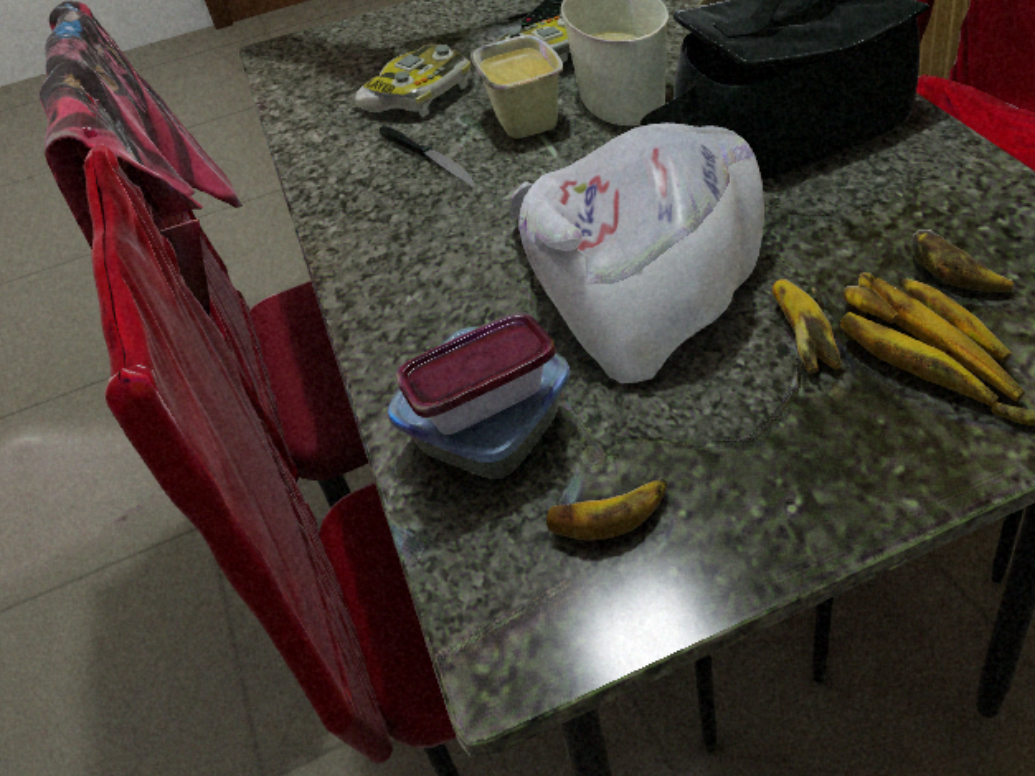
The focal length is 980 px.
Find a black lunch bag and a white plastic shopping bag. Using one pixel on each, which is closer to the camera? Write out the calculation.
Black lunch bag: at (824, 99), depth ≈ 104.4 cm
White plastic shopping bag: at (659, 189), depth ≈ 86.6 cm
Depths: 86.6 < 104.4
Closer to the camera: white plastic shopping bag
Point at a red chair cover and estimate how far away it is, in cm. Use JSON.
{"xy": [167, 369], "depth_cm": 71.0}
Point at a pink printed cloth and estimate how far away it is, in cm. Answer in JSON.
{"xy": [146, 141], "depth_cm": 111.1}
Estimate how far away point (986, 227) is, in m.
0.966
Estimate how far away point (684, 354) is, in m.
0.879
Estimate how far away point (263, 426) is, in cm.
107.5
